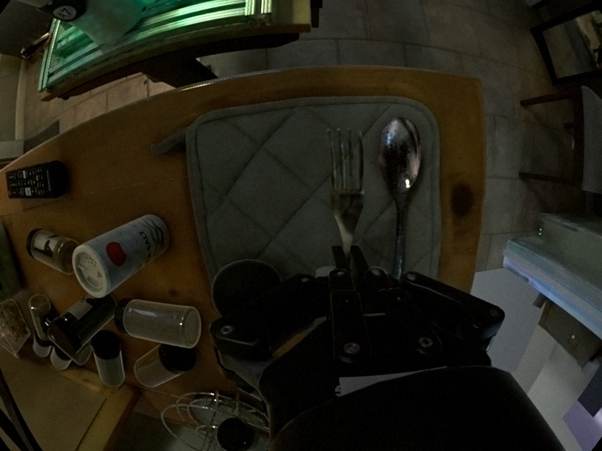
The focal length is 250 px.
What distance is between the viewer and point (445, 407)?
3.0 cm

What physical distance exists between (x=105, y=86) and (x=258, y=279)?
1.589 m

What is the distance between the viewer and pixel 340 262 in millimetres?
145

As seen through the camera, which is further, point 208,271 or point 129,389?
point 129,389

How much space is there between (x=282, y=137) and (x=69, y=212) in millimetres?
281

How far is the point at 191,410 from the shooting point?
0.981 feet

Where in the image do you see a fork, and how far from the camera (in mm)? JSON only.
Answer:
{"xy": [341, 208], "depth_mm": 160}

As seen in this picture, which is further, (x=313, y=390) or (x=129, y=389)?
(x=129, y=389)

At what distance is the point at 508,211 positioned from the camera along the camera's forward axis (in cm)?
104.3

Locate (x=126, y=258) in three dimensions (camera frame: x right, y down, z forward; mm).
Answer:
(-128, 24, 154)

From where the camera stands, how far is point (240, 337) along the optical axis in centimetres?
8.1

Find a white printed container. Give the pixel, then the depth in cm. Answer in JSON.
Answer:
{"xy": [143, 245], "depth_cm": 17.7}

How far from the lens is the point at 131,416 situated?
331 mm

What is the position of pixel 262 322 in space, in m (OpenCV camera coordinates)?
(-0.015, 0.037, 0.090)

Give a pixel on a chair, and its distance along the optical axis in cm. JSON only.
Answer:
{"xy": [582, 178], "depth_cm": 55.9}

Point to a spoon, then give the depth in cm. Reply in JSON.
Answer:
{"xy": [393, 160], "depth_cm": 18.5}

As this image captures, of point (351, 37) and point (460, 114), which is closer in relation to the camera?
point (460, 114)

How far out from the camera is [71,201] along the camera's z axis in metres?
0.217

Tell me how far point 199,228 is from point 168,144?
0.256 feet

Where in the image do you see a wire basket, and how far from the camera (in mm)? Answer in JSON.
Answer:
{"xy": [220, 407], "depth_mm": 278}

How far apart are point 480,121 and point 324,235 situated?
181 millimetres

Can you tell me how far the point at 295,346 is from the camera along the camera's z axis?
0.082 meters
